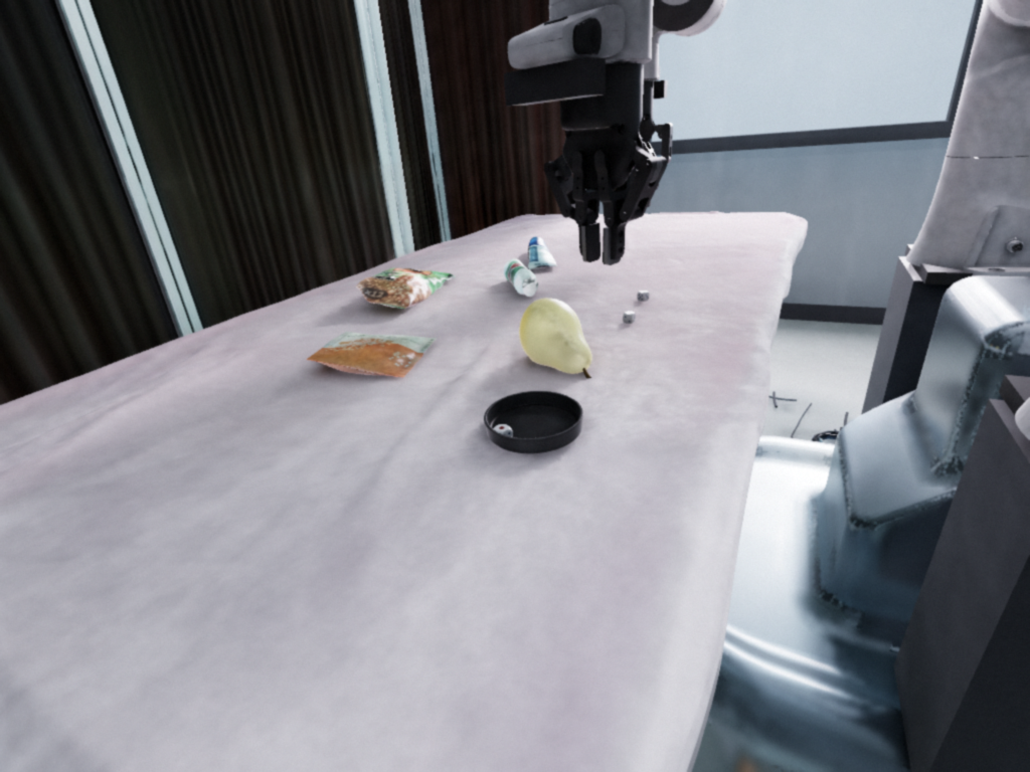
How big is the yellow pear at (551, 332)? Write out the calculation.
True size ≈ 7.4 cm
Edges: (520, 322), (587, 344)
Apparent size = √((587 − 520)² + (344 − 322)²) = 71 px
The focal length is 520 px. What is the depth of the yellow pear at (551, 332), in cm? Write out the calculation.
Distance from the camera = focal length × true size ÷ apparent size = 520 × 7.4 ÷ 71 = 54.2 cm
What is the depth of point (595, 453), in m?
0.40
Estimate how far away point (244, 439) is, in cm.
46.2
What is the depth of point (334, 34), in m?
0.94
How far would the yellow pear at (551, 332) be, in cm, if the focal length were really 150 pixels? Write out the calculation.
Distance from the camera = focal length × true size ÷ apparent size = 150 × 7.4 ÷ 71 = 15.6 cm
